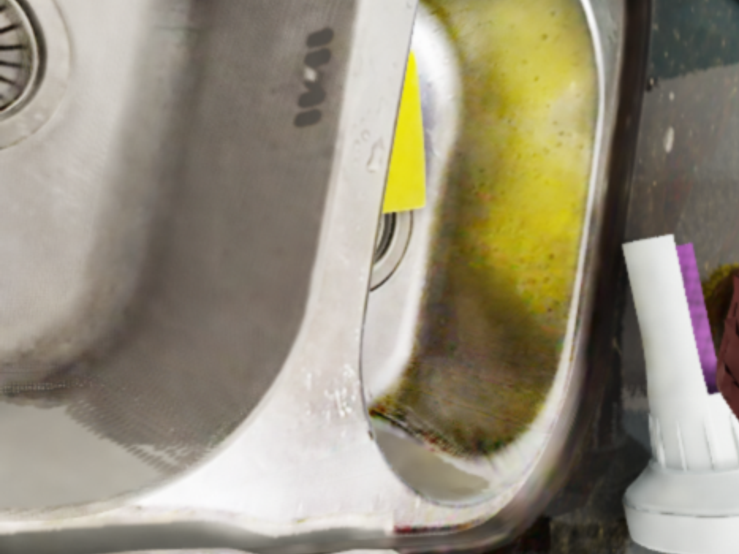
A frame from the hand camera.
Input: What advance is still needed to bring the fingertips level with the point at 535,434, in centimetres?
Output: Still 31.4 centimetres.
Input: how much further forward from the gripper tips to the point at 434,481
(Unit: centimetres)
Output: 28.5 centimetres.
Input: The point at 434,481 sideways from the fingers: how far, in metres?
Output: 0.026 metres right or so.
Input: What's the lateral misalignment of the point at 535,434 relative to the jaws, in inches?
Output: Should be 3.6 inches right.
